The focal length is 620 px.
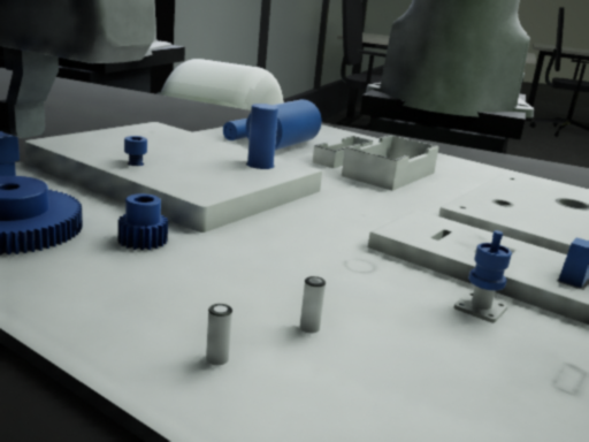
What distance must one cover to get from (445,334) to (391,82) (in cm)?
50.0

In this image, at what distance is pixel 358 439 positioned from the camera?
176 mm

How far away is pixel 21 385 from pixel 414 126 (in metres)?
0.537

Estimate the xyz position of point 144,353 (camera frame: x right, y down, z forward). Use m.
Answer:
(-0.049, 0.044, 0.205)

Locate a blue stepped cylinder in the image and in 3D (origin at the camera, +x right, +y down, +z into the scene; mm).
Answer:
(488, 258), at (76, 15, 245)

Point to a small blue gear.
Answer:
(147, 222)

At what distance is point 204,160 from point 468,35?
1.233ft

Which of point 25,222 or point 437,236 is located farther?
point 437,236

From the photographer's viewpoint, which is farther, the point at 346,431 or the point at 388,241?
the point at 388,241

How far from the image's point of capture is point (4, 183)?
0.285 meters

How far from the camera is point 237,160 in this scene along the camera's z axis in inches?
15.09

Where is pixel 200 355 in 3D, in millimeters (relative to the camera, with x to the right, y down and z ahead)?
(-31, 44, 207)

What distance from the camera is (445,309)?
0.255 meters

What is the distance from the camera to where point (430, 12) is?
64.3 cm

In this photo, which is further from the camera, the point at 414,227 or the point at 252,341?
the point at 414,227

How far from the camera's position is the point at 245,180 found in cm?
34.8

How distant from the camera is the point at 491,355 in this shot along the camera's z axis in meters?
0.225

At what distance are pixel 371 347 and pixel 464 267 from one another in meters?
0.080

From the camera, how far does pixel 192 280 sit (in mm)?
257
